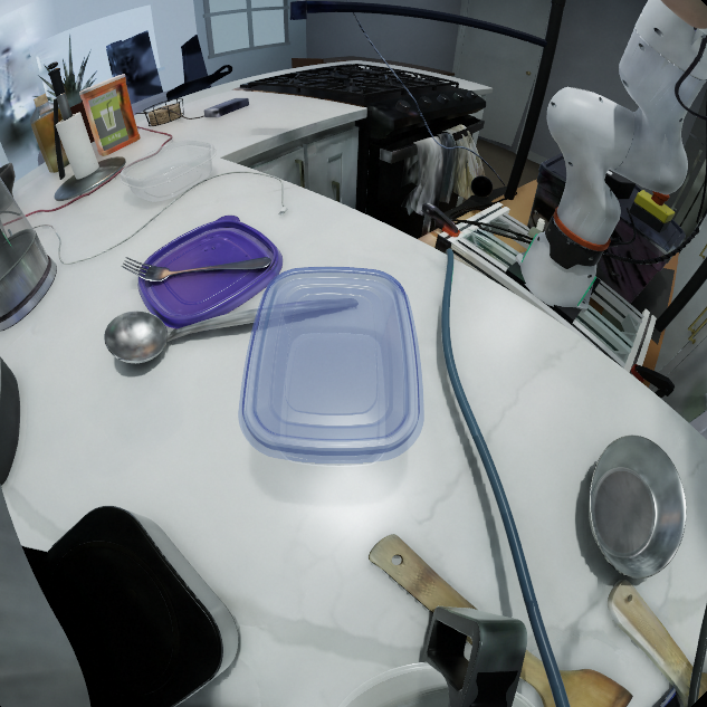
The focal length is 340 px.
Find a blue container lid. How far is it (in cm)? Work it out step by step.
Position in the image: (314, 401)
Edges: (244, 365), (421, 365)
Size in the image = 421 − 244 = 177 px
Physical size ≈ 11.6 cm
Distance from the camera = focal length × physical size ÷ size in the image = 340 × 11.6 ÷ 177 = 22.3 cm
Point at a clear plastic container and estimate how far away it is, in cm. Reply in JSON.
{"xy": [142, 173], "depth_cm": 53.6}
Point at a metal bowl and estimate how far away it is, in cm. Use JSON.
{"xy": [634, 519], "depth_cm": 20.8}
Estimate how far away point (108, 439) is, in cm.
25.5
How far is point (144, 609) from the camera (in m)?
0.14
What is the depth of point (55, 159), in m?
0.67
